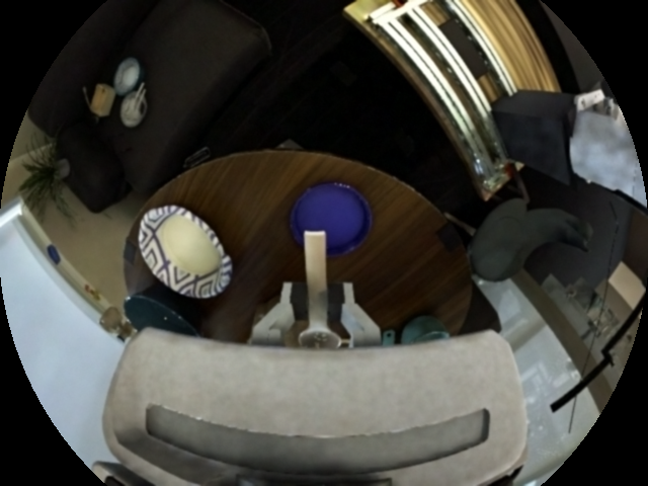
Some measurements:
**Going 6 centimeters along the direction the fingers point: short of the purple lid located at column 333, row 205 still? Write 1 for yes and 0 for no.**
1

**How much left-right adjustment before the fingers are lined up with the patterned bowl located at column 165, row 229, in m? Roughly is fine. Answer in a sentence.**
With respect to the gripper tips, the lateral displacement of the patterned bowl located at column 165, row 229 is 0.23 meters left.

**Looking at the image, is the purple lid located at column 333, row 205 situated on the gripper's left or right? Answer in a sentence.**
For alignment with the purple lid located at column 333, row 205, the direction of travel is right.

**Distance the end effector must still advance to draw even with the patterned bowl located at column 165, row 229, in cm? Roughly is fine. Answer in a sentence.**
Ignoring sideways offset, the patterned bowl located at column 165, row 229 is ahead of the fingertips along the approach axis by 14 centimeters.

